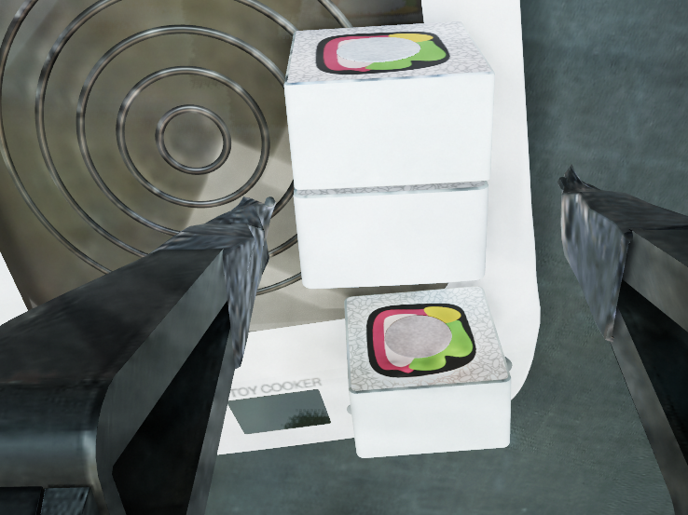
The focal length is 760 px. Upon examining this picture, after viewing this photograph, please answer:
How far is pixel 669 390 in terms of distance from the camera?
11.7 cm

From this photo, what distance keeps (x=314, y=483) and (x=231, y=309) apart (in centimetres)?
17.5

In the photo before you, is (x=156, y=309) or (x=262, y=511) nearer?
(x=156, y=309)

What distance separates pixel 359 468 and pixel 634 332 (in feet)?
0.57

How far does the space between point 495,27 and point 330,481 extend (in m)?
0.18

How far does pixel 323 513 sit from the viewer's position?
0.965 feet

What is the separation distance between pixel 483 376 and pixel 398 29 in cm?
7.8

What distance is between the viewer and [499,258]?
0.638ft

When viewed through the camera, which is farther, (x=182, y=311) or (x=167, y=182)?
(x=167, y=182)

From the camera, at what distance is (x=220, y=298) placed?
0.400ft

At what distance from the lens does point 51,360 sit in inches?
3.25

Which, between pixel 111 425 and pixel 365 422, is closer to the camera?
pixel 111 425

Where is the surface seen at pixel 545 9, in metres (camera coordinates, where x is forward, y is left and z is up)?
(0.194, -0.052, 0.064)

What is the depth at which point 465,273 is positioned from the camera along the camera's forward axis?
5.98 inches

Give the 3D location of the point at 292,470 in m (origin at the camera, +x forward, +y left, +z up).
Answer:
(0.282, 0.019, -0.078)

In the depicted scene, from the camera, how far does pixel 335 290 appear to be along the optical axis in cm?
19.9

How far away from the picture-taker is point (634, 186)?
220mm
